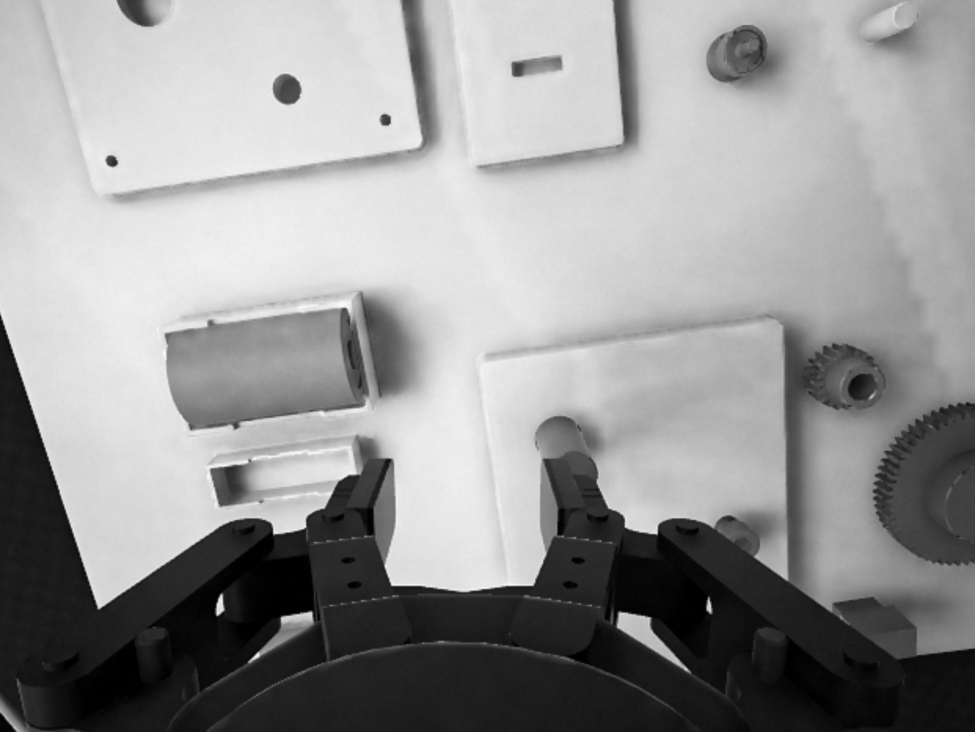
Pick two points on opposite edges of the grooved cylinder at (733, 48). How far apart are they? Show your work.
Physical size ≈ 1.5 cm
Edges: (724, 33), (748, 73)
Size in pixels = √((748 − 724)² + (73 − 33)²) = 47 px
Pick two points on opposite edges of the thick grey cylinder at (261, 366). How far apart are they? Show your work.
Physical size ≈ 3.3 cm
Edges: (255, 319), (269, 416)
Size in pixels = √((269 − 255)² + (416 − 319)²) = 98 px
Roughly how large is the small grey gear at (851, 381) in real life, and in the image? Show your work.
Physical size ≈ 2.7 cm
Edges: (808, 360), (880, 396)
Size in pixels = √((880 − 808)² + (396 − 360)²) = 80 px
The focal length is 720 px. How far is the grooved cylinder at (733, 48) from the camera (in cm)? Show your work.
Depth = focal length × physical size ÷ size in pixels = 720 × 1.5 ÷ 47 = 23.0 cm
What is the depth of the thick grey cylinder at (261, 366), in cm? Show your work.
Depth = focal length × physical size ÷ size in pixels = 720 × 3.3 ÷ 98 = 24.2 cm
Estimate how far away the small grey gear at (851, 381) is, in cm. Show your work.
Depth = focal length × physical size ÷ size in pixels = 720 × 2.7 ÷ 80 = 24.3 cm
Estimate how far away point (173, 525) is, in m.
0.281
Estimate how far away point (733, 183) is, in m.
0.247
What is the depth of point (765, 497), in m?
0.266
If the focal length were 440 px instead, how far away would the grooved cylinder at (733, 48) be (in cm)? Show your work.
Depth = focal length × physical size ÷ size in pixels = 440 × 1.5 ÷ 47 = 14.0 cm
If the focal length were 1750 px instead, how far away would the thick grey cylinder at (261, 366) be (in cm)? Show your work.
Depth = focal length × physical size ÷ size in pixels = 1750 × 3.3 ÷ 98 = 58.9 cm
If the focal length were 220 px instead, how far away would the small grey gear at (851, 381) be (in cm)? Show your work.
Depth = focal length × physical size ÷ size in pixels = 220 × 2.7 ÷ 80 = 7.4 cm
